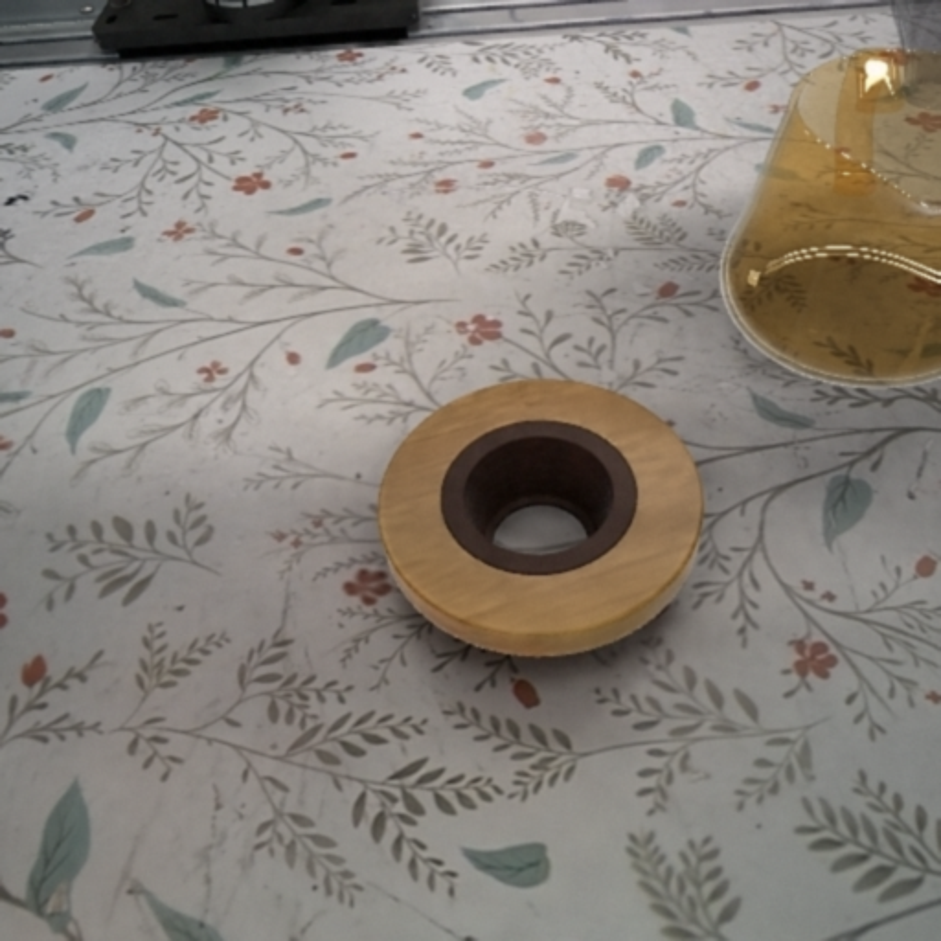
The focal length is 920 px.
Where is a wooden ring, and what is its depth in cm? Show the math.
Pixel: (524, 451)
Endpoints: (378, 517), (703, 517)
Span in the image = 703 - 378 = 325 px
Actual span ≈ 9.8 cm
Depth = focal length · actual span / span in the image = 920 · 9.8 / 325 = 27.7 cm
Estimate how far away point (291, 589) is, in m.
0.30
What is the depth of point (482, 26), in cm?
55.1
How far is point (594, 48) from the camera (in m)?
0.52
